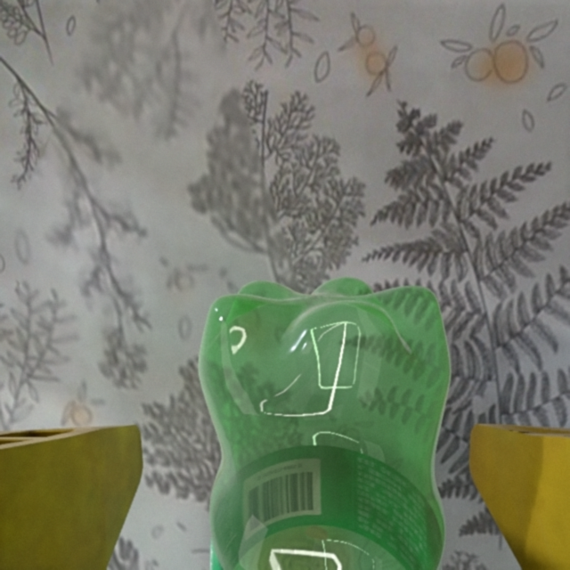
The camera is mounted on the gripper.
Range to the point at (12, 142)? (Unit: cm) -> approx. 12.0 cm
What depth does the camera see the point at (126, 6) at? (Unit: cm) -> approx. 11.4 cm
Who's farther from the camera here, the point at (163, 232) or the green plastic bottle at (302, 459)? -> the point at (163, 232)
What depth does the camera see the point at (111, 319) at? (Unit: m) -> approx. 0.125 m
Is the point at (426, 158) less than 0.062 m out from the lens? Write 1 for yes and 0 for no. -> 0
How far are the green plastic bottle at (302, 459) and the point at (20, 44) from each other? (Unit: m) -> approx. 0.154 m
